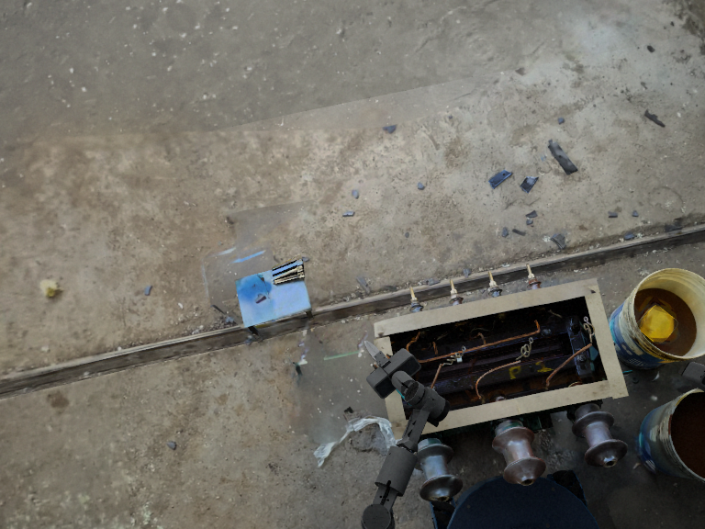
the dark chip at (565, 167) to the blue topped stool at (270, 302) straight line: 1.33m
front-most of the spot at pixel (610, 419), the metal floor rail at (240, 338): the spot at pixel (610, 419)
the dark chip at (565, 167) camera range: 2.89m
estimated depth of the blue topped stool at (270, 302): 2.59m
the spot at pixel (402, 365) distance to camera: 1.86m
the spot at pixel (664, 281) depth from viewpoint: 2.49m
